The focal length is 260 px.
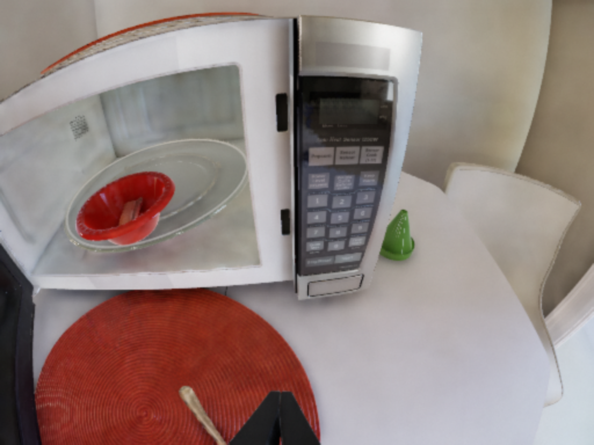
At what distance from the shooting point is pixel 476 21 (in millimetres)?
441

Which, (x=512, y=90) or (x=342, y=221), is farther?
(x=512, y=90)

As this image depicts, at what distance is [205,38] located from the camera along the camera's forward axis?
0.468 ft

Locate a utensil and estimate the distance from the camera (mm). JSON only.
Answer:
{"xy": [198, 411], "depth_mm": 201}

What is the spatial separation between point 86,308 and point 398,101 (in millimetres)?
461

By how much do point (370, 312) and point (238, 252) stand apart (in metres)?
0.183

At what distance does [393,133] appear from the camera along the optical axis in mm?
178

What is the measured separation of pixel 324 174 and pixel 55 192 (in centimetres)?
50.3

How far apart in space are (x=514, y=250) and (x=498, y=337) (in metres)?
0.531

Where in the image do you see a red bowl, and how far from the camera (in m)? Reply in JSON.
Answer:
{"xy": [107, 225], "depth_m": 0.302}

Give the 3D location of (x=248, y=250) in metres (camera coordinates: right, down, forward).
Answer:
(-0.059, 0.035, 0.316)

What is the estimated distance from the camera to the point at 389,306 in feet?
1.028

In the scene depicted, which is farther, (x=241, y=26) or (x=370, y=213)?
(x=370, y=213)

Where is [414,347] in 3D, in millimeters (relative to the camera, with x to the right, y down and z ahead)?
(141, 149, 265)

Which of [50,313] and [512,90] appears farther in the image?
[512,90]

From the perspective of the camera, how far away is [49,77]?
0.122 m

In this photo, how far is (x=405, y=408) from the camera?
0.207m

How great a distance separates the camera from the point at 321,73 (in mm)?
145

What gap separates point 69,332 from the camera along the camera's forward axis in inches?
9.69
